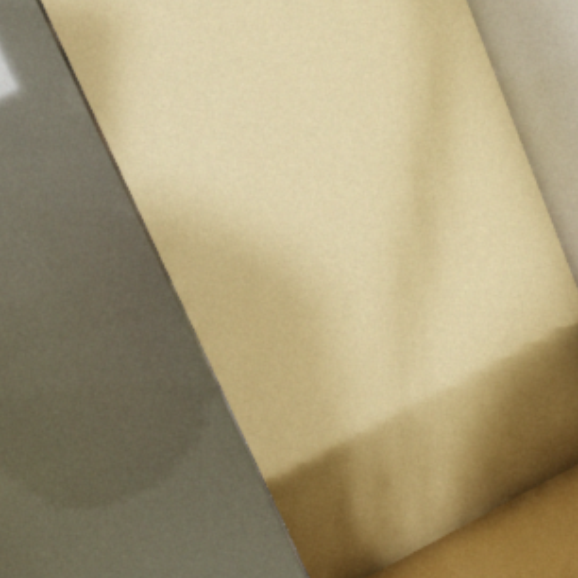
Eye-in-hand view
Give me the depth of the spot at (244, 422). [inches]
That's 16.6 inches.

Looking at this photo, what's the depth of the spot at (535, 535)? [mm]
About 420 millimeters from the camera.

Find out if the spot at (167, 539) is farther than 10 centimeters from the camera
yep

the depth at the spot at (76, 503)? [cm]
Its depth is about 23.7 centimeters.

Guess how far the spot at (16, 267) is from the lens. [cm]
It's about 22.9 centimeters away.

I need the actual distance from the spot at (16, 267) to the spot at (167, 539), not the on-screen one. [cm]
Roughly 5.7 centimeters.

